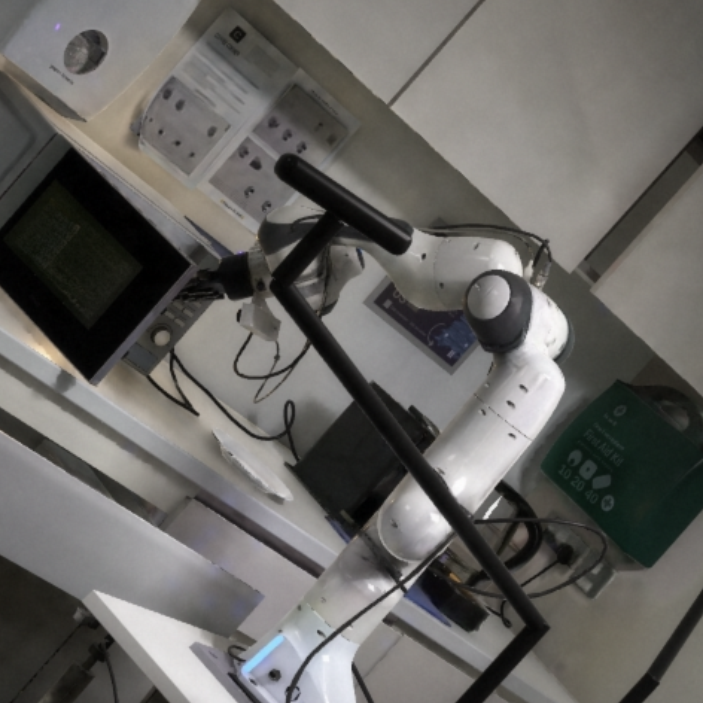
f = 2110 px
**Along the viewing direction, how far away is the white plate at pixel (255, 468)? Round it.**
about 12 ft

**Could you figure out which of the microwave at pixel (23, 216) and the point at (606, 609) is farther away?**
the point at (606, 609)

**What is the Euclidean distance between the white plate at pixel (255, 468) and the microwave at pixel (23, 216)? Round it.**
about 2 ft

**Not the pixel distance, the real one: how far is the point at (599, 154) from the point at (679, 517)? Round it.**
about 3 ft

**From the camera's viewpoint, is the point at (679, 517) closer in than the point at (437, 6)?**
no

